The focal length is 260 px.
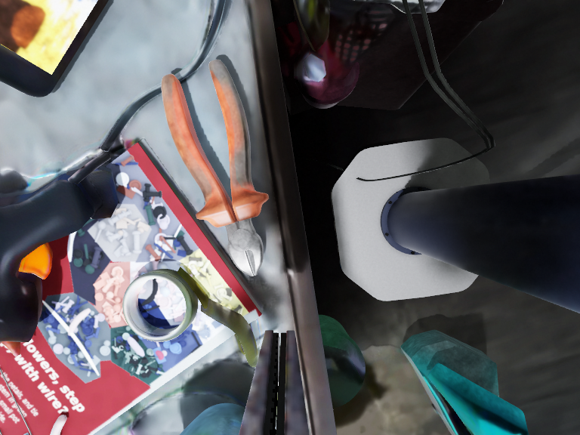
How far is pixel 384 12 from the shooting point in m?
0.464

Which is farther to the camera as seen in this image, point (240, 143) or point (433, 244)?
point (433, 244)

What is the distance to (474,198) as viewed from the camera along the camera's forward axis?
45.7cm

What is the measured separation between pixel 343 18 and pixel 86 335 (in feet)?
1.985

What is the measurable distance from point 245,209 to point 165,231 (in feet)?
0.216

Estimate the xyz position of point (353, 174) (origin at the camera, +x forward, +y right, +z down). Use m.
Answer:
(0.824, 0.197, -0.136)

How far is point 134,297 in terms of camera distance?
0.196 m

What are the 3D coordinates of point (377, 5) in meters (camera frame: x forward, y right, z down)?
(0.452, 0.150, -0.364)

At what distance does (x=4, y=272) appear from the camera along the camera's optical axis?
0.571 feet

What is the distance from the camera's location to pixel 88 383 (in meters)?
0.206

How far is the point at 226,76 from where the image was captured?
0.604 feet

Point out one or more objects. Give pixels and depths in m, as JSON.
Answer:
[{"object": "dark cable", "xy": [202, 53], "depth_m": 0.192}, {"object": "black glue gun", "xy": [33, 260], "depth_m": 0.182}, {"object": "orange handled cutting pliers", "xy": [195, 161], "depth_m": 0.186}]

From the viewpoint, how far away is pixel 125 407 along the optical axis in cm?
20.6

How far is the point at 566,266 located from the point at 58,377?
0.489m

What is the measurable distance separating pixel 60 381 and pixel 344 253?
28.44 inches

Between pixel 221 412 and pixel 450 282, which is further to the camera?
pixel 450 282

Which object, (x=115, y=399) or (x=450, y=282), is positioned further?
(x=450, y=282)

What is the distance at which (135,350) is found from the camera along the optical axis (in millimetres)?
204
